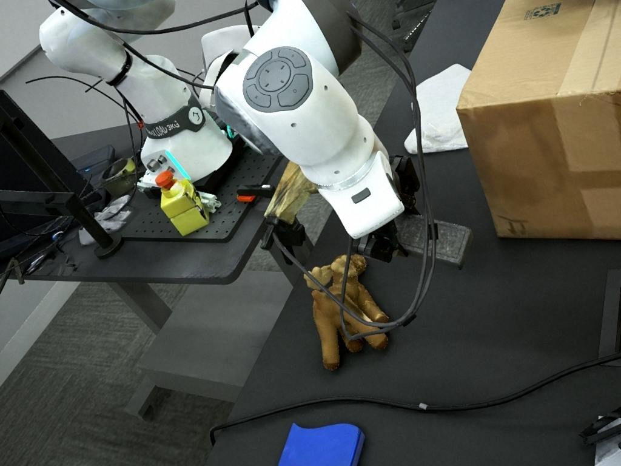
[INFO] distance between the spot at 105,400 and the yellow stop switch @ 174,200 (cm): 143.4
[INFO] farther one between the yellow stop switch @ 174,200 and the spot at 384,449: yellow stop switch @ 174,200
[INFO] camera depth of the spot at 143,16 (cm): 104.7
